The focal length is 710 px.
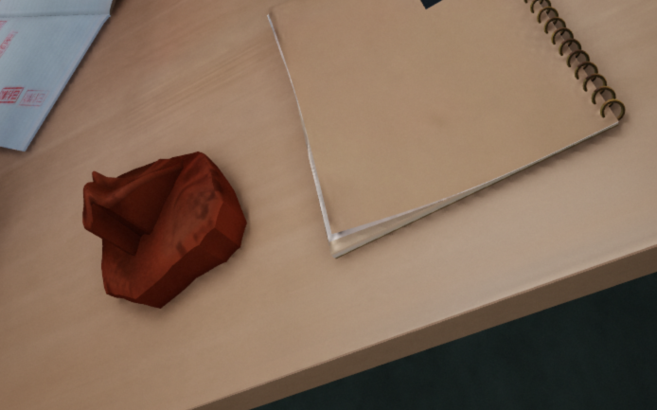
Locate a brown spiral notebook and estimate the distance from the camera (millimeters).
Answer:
(396, 112), 398 millimeters

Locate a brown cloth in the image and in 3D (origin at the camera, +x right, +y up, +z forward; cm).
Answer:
[157,229], at (-10.3, -1.5, 42.6)

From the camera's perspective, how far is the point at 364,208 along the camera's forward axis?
1.215 feet

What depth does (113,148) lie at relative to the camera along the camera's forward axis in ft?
1.771

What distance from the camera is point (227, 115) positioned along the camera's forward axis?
48.9cm

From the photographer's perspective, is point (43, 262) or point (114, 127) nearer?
point (43, 262)

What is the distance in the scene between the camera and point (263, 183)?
43.8 centimetres

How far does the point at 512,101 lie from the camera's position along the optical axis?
364 mm

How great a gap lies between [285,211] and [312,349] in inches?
3.60

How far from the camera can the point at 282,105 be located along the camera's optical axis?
0.465m

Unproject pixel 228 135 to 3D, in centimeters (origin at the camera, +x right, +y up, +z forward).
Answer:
(-6.8, 4.7, 47.8)

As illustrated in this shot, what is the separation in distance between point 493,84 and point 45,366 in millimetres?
329

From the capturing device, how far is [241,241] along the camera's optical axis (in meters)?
0.423

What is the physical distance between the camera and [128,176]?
49.8 centimetres

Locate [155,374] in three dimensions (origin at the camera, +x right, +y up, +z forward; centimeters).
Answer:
(-9.9, -9.7, 40.6)

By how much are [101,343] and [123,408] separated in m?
0.052

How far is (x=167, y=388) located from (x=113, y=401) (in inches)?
1.58

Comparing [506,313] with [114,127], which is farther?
[114,127]

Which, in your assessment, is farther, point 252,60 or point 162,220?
point 252,60
